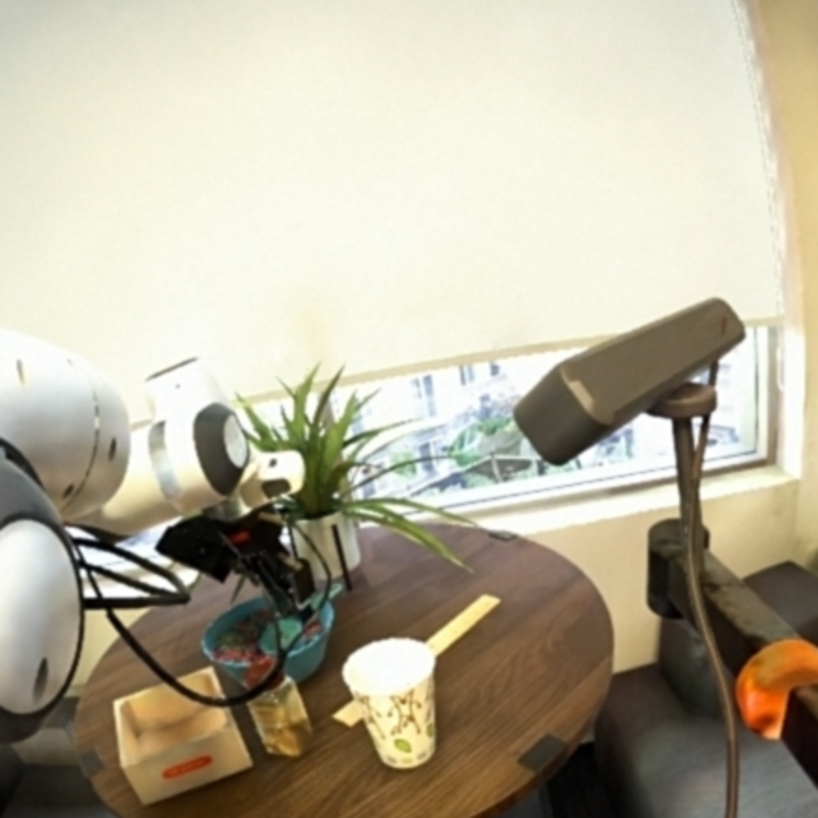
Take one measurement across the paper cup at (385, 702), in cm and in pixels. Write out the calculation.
True size: about 7.3 cm
Edges: (357, 702), (433, 702)
Apparent size = 433 - 357 = 76 px
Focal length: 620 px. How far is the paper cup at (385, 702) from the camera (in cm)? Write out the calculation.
Depth = focal length * true size / apparent size = 620 * 7.3 / 76 = 59.6 cm
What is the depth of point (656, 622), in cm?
160.8
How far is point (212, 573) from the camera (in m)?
0.603
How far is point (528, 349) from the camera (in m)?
1.392
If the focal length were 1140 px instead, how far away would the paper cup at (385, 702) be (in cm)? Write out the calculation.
Depth = focal length * true size / apparent size = 1140 * 7.3 / 76 = 109.5 cm
